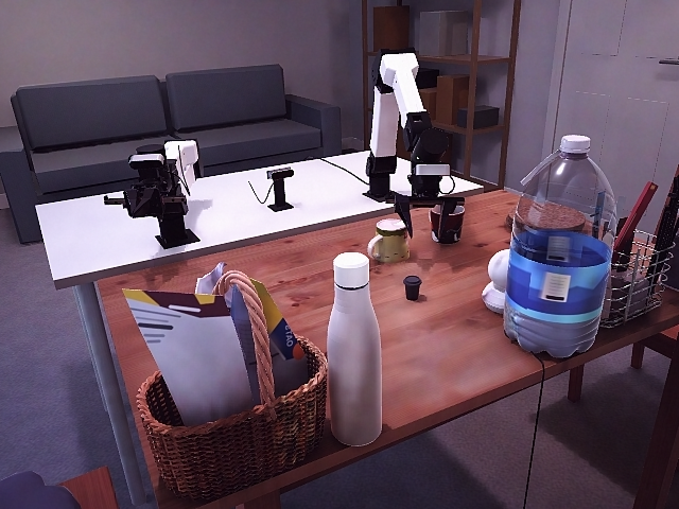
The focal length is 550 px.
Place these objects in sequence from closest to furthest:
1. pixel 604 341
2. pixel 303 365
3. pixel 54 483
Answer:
pixel 303 365 → pixel 604 341 → pixel 54 483

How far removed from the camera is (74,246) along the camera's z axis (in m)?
1.35

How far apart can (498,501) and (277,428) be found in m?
1.13

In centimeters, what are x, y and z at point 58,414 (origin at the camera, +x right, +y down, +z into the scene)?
(-99.0, 56.3, 193.4)

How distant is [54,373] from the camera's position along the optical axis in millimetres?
2153

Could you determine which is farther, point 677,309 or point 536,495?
point 536,495

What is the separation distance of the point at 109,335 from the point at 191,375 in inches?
78.23

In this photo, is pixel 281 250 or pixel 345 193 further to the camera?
pixel 345 193

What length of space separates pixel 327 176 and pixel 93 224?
0.74 metres

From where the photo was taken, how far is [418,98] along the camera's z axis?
124.9cm

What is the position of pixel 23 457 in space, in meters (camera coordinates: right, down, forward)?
(-1.007, 0.648, 1.748)

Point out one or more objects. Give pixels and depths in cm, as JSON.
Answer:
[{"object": "white packet", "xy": [192, 336], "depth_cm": 59.2}, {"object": "large clear water bottle", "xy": [561, 232], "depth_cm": 80.1}, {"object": "white drink bottle", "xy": [359, 341], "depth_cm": 66.2}, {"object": "brown wicker basket", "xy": [279, 426], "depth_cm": 65.3}, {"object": "yellow-green coffee cup", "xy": [396, 241], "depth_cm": 122.4}]

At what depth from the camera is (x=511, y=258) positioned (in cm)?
88.9

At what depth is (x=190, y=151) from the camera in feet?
4.80

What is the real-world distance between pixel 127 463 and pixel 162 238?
25.26 inches

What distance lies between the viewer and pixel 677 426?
1291 millimetres

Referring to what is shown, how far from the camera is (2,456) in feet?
5.76

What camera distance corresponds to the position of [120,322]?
1043 millimetres
